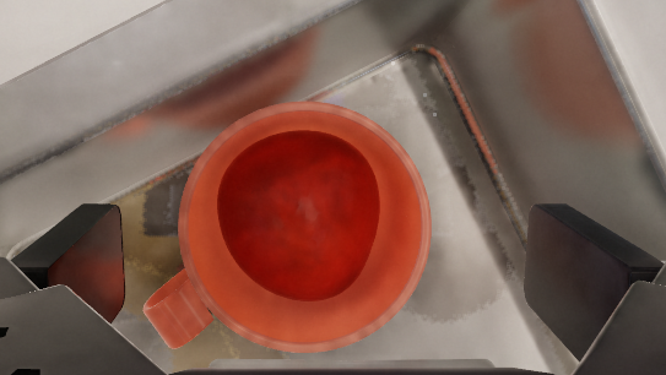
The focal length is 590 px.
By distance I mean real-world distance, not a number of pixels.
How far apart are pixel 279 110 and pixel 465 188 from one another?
70 millimetres

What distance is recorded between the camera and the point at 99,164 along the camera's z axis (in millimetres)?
125

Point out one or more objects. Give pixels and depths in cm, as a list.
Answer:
- red fruit [330,207]: 13.1 cm

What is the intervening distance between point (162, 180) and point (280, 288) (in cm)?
5.3

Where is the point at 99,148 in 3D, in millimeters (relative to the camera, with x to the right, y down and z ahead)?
(-45, -7, 113)

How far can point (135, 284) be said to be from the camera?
6.78 inches

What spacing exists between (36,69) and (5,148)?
0.015 metres

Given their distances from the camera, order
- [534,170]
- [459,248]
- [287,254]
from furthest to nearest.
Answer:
[459,248], [534,170], [287,254]

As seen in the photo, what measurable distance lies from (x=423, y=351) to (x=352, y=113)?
0.273 feet

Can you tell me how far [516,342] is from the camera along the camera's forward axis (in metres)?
0.181

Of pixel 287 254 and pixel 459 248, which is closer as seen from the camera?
pixel 287 254

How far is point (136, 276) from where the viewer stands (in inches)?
6.77

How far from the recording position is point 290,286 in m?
0.141

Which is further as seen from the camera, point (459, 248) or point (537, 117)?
point (459, 248)

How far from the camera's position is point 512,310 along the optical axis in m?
0.180

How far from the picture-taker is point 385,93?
172 mm

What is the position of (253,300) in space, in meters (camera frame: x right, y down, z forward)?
(-0.020, 0.029, 0.149)

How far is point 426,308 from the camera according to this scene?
0.584ft
